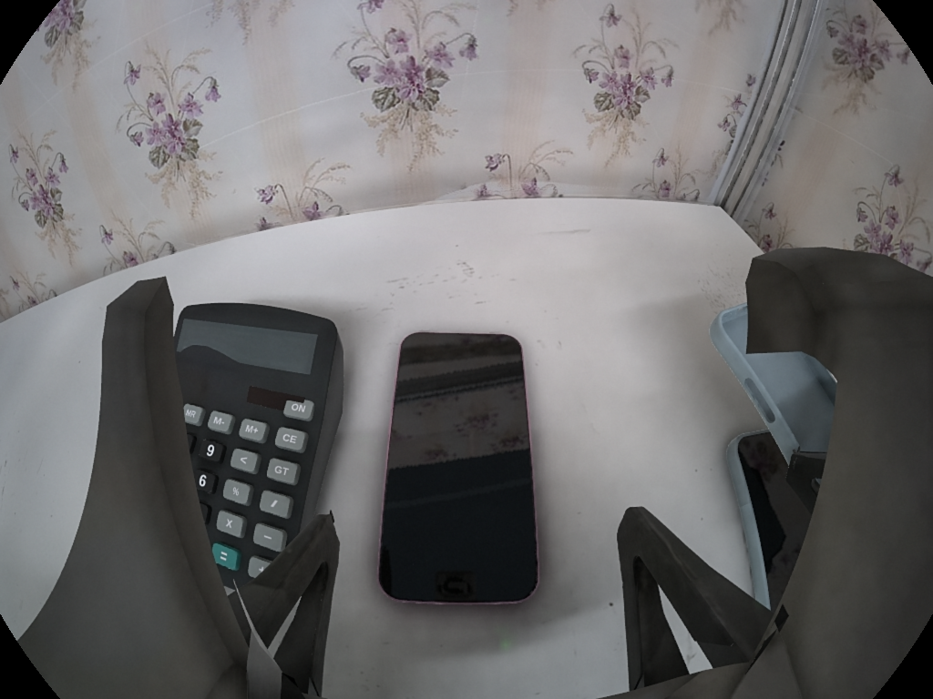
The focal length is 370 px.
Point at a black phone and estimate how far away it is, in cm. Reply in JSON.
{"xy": [439, 456], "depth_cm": 17.3}
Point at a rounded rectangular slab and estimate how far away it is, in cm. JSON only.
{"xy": [738, 481], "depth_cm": 16.3}
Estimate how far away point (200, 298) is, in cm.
24.2
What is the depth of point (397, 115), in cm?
28.1
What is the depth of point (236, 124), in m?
0.24
